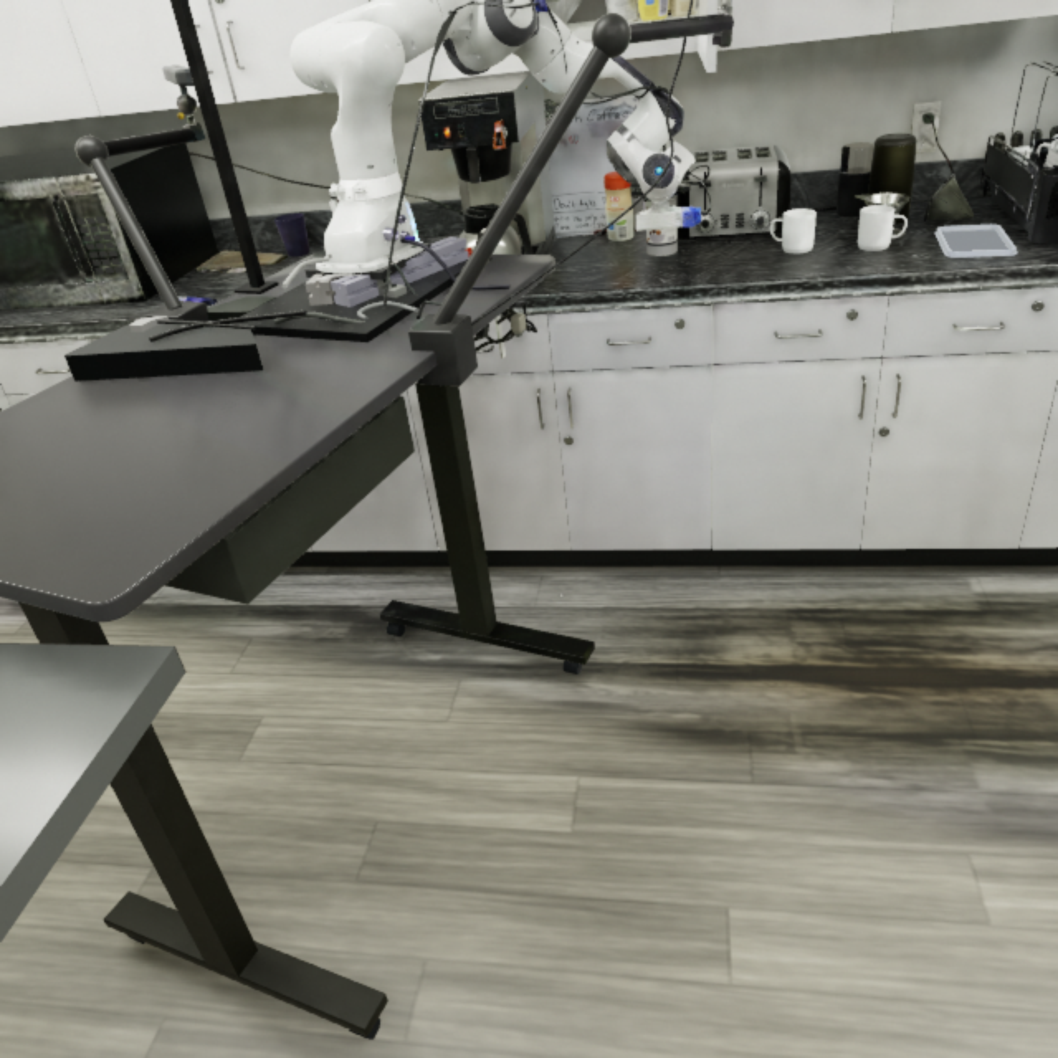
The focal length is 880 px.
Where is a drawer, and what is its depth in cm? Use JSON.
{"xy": [1019, 324], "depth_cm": 202.2}
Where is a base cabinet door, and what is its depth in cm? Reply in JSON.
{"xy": [787, 415], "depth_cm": 222.7}
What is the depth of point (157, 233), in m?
2.496
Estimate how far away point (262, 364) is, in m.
1.415
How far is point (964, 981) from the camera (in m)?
1.523
